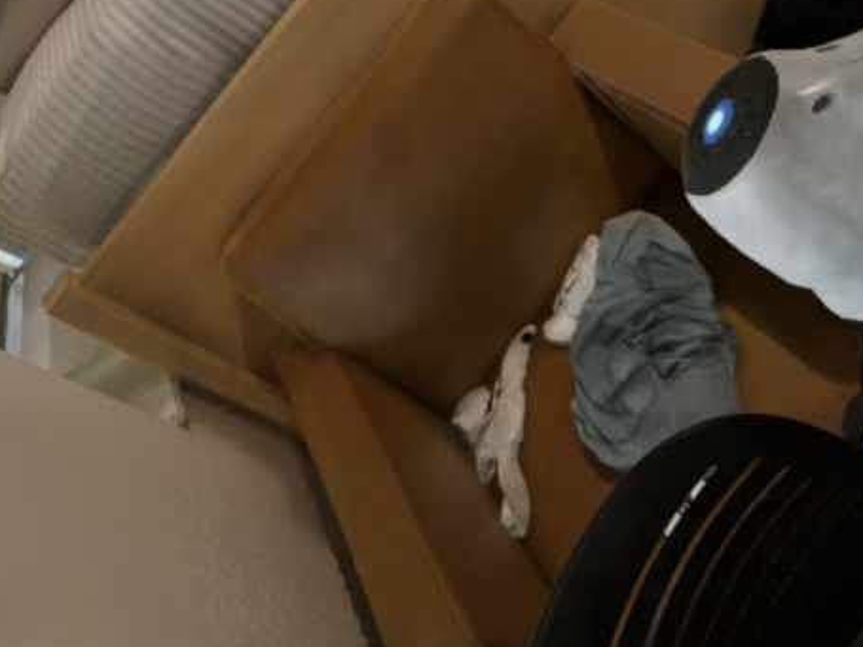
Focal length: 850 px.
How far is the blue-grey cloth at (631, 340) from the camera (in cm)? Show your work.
Real size: about 21.7 cm
Edges: (572, 366), (718, 303)
Apparent size = sqrt((718 - 572)^2 + (366 - 303)^2) = 159 px
Depth = focal length * real size / apparent size = 850 * 21.7 / 159 = 116.0 cm
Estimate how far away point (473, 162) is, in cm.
124.9
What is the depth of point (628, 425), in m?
1.094
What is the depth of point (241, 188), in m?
1.377
